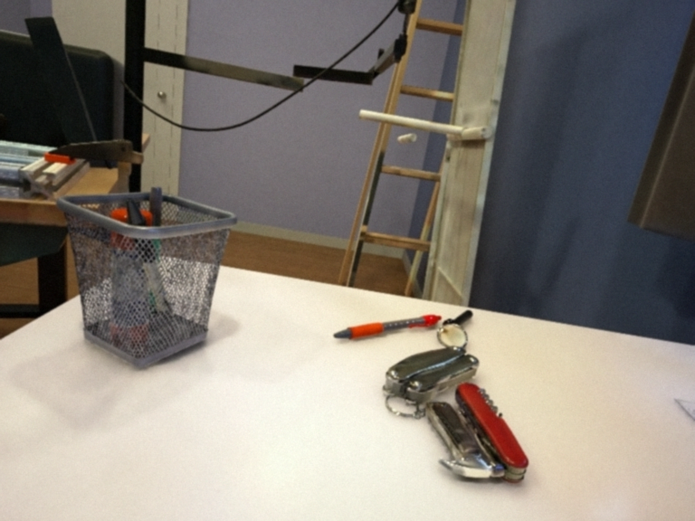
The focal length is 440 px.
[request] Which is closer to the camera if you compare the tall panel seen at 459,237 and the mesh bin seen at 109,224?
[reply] The mesh bin
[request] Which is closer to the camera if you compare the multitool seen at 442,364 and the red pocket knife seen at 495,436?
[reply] The red pocket knife
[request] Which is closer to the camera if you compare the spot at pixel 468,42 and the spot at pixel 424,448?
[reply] The spot at pixel 424,448
